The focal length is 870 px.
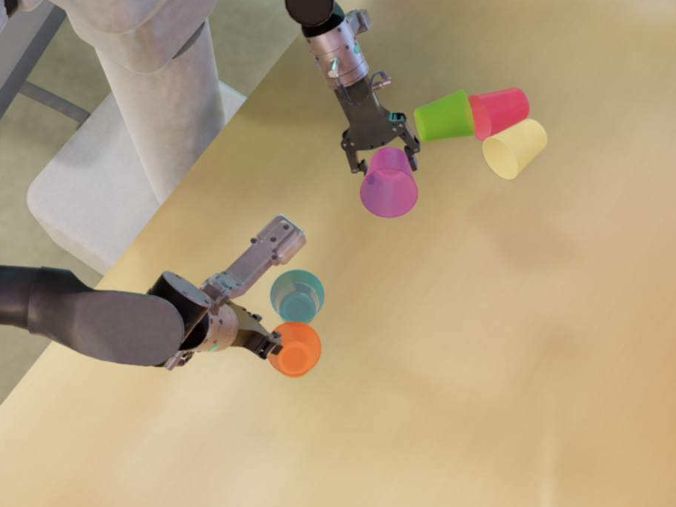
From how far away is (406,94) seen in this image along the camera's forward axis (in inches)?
55.30

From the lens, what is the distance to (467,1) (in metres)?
1.465

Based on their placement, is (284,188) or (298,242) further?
(284,188)

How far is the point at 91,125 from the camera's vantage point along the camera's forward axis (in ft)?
6.225

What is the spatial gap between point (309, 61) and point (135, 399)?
0.596 meters

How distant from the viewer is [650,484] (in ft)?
4.009

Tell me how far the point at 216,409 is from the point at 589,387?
541mm

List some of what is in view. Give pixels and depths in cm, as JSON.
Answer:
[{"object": "purple plastic cup", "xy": [378, 190], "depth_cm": 117.7}, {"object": "teal blue plastic cup", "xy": [301, 285], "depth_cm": 125.3}, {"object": "green plastic cup", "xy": [436, 125], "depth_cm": 133.0}, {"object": "yellow plastic cup", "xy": [524, 140], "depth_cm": 131.6}]

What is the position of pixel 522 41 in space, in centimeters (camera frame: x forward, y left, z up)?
(144.5, -30.7, 35.3)

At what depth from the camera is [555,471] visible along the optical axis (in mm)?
1223

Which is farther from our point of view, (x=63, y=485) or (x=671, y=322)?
(x=671, y=322)

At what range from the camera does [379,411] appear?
124.1cm

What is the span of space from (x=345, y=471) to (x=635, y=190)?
0.633 m

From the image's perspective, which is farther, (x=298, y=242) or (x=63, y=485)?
(x=63, y=485)

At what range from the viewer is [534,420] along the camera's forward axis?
1.245m

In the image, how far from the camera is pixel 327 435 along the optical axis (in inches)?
48.34

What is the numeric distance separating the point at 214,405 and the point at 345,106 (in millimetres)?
458

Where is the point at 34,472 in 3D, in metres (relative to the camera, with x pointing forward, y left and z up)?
(1.198, 0.411, -0.297)
